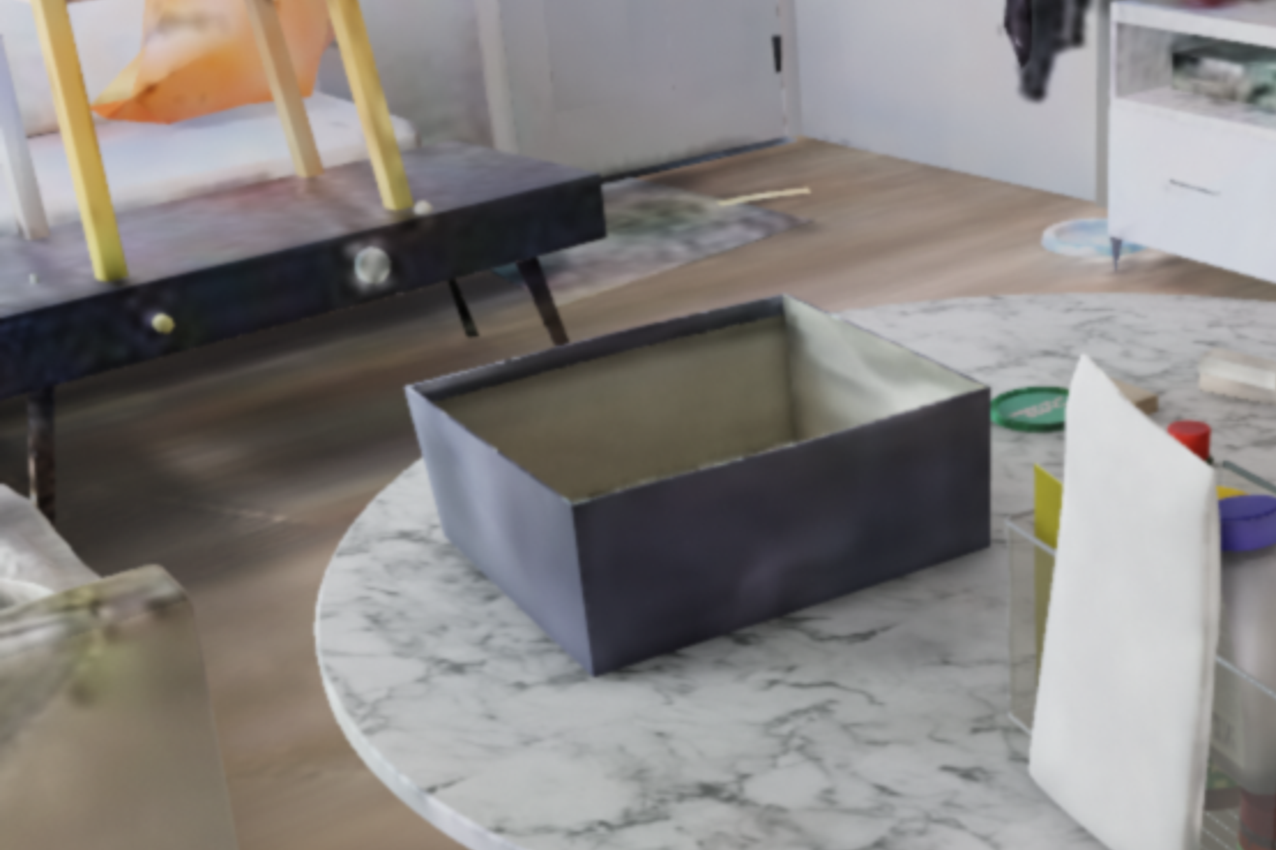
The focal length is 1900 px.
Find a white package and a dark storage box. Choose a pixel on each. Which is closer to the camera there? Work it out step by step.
White package: at (1109, 731), depth ≈ 95.6 cm
Dark storage box: at (705, 507), depth ≈ 116.7 cm
Compare the depths: 95.6 < 116.7
Answer: white package
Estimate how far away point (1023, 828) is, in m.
1.00
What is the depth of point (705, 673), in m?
1.17
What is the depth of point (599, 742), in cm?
109.9
